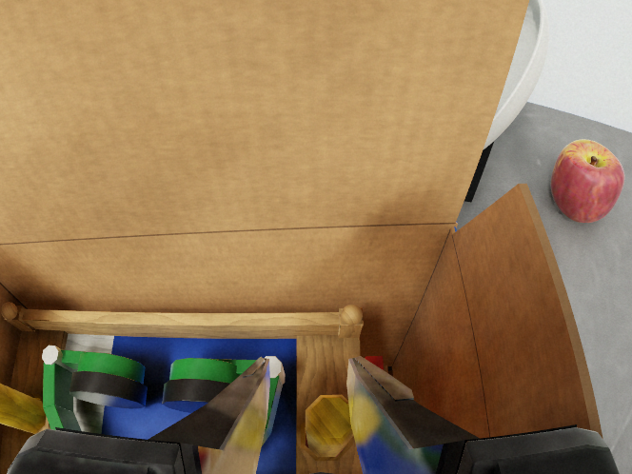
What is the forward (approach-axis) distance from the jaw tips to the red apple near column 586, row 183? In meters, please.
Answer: 0.201 meters
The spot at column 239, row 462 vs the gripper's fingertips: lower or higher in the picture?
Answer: lower
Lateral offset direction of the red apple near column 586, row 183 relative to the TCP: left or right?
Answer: right
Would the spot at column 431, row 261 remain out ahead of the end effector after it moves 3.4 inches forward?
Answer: no
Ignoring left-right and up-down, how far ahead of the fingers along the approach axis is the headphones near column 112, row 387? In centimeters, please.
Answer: 2.1 centimeters
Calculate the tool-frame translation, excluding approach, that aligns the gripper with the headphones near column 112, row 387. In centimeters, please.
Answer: left: 7.8 centimeters; down: 2.4 centimeters
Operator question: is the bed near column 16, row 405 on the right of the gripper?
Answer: no
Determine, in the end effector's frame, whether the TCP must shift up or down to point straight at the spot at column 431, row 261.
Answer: up
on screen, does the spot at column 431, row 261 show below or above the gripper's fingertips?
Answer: above
